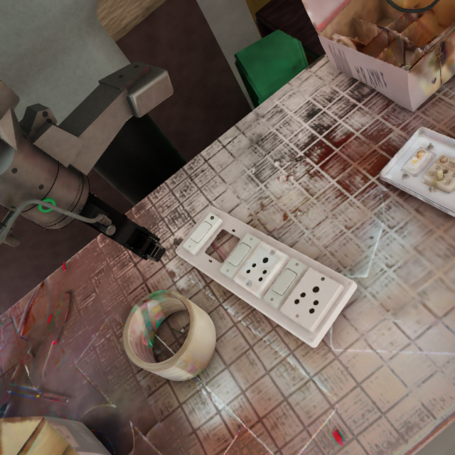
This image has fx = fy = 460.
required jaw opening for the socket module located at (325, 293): 0.043 meters
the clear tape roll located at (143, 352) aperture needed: 0.108 meters
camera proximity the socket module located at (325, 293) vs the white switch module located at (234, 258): the socket module
